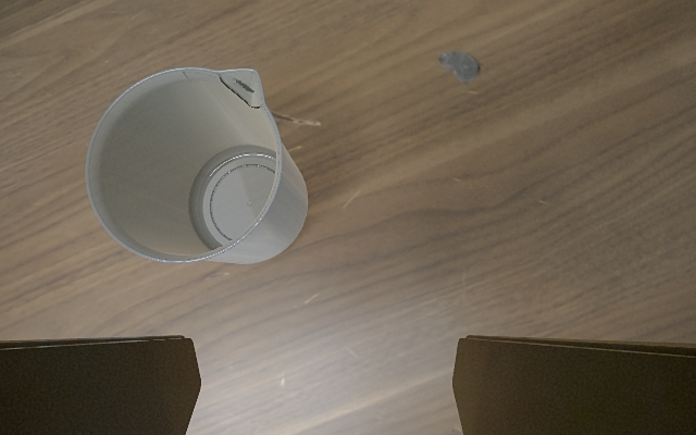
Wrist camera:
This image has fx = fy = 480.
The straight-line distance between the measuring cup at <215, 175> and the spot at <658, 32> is 26.5 centimeters.
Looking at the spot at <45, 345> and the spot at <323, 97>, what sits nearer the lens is the spot at <45, 345>.
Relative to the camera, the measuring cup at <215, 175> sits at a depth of 27.9 centimeters.
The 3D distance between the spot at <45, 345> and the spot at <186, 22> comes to 29.4 centimeters.
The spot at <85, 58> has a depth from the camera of 30.0 centimeters.
